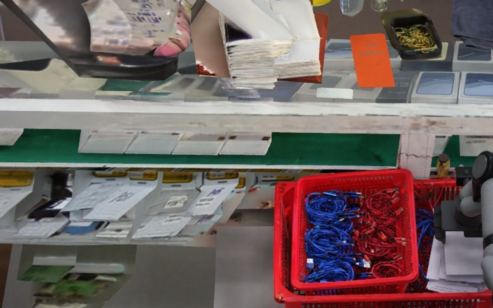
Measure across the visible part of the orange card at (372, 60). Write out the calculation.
Real size ≈ 7.3 cm
Edges: (354, 64), (389, 58)
Size in pixels = √((389 − 354)² + (64 − 58)²) = 36 px
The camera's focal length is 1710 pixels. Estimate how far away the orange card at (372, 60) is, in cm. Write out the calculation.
Depth = focal length × real size ÷ size in pixels = 1710 × 7.3 ÷ 36 = 346.8 cm
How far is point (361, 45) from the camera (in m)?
3.461
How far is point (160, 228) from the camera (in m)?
3.602
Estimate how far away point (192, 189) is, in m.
3.522
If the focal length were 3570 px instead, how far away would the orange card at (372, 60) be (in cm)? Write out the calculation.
Depth = focal length × real size ÷ size in pixels = 3570 × 7.3 ÷ 36 = 723.9 cm
